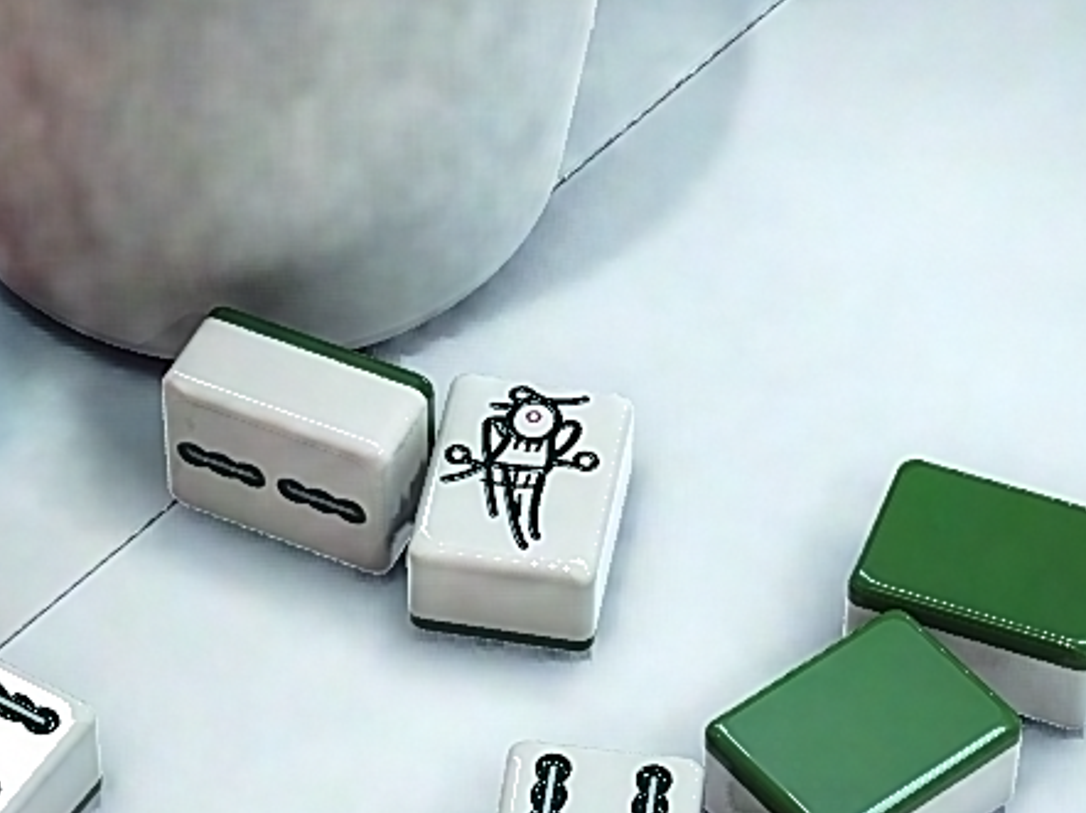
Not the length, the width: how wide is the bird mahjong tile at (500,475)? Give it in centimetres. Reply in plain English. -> 3.6 cm or so.
